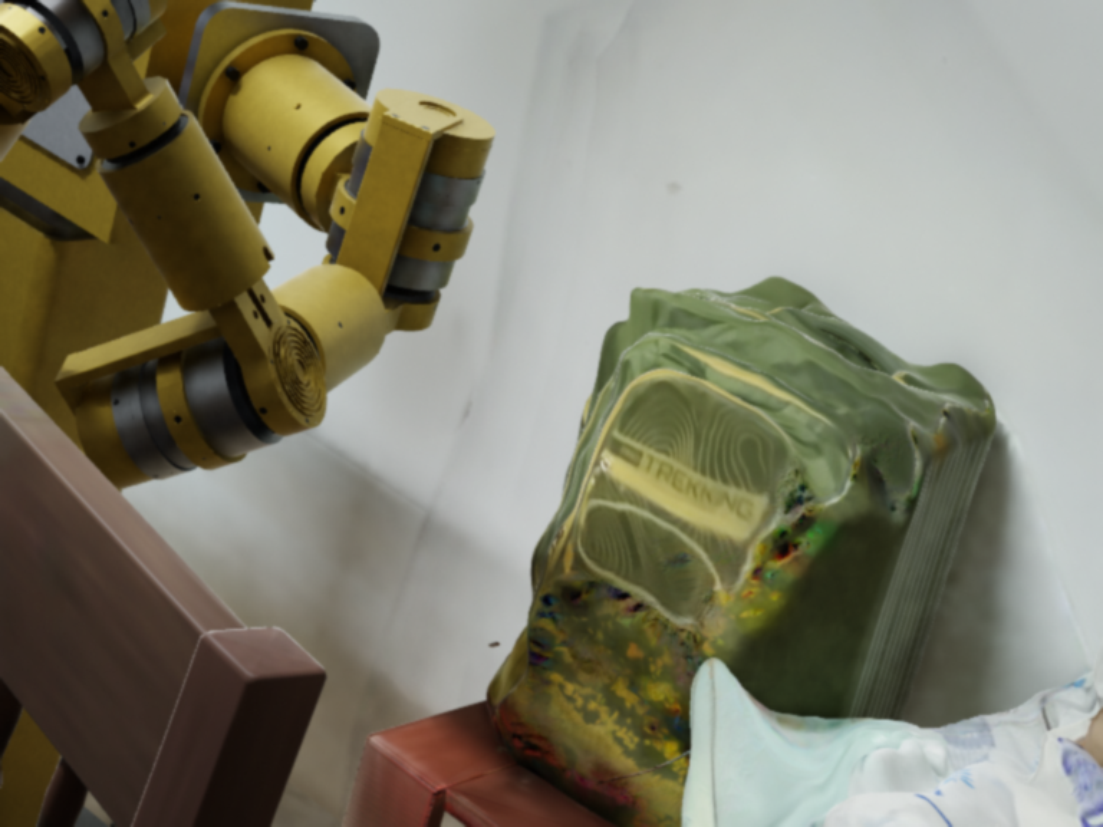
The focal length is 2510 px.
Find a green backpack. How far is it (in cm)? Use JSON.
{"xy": [823, 452], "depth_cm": 203.5}
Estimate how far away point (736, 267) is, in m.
2.389
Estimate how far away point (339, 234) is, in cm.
186.1
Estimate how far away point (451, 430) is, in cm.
264.8
